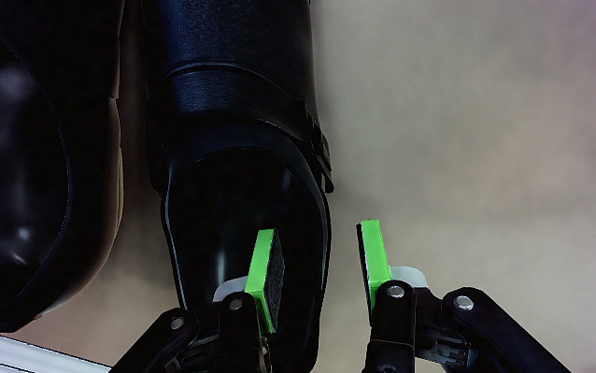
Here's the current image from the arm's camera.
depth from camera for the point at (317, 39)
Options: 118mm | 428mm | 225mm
225mm
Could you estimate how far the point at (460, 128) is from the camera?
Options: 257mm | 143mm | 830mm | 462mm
257mm
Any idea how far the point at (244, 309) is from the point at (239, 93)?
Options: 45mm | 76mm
76mm
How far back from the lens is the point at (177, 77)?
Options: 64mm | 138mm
138mm
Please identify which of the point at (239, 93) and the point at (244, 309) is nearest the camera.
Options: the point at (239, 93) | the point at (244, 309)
the point at (244, 309)
